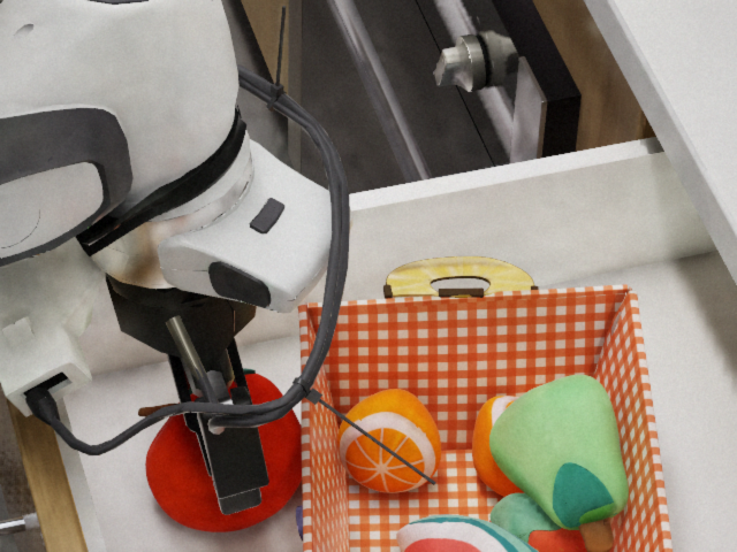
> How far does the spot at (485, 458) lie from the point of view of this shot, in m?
1.42
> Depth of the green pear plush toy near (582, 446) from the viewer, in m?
1.36
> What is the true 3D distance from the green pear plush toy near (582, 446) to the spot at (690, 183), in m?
0.17
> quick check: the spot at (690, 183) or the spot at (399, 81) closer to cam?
spot at (690, 183)
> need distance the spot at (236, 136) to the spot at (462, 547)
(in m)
0.26
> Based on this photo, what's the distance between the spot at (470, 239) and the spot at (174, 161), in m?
0.34
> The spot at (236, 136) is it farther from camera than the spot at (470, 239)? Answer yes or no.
No
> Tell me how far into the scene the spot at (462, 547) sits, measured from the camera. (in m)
1.35
